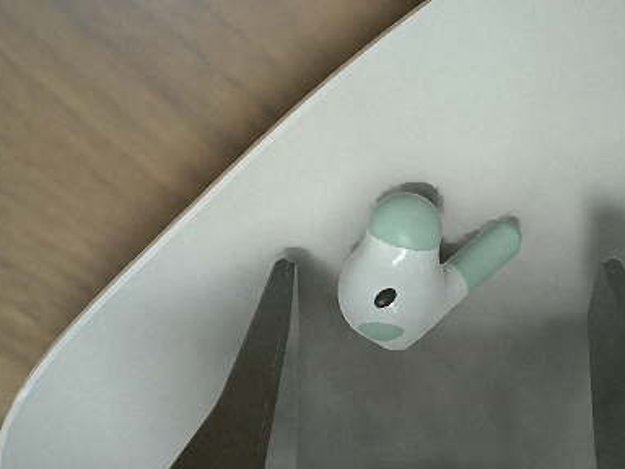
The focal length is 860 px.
(1) Depth to the earbud located at (406, 284), please.
Solution: The earbud located at (406, 284) sits about 120 millimetres away.
(2) At what distance from the camera does the spot at (108, 460) appear?
Solution: It's 139 millimetres away.
(3) what depth is the spot at (171, 10) at
Solution: Looks like 118 millimetres.
(4) Tell me which of the spot at (474, 194) and the spot at (513, 409) sits nearer to the lens.
Solution: The nearer one is the spot at (474, 194).
(5) Which is the more faraway one, the spot at (617, 232) or the spot at (191, 297)?
Solution: The spot at (617, 232), it's more distant.
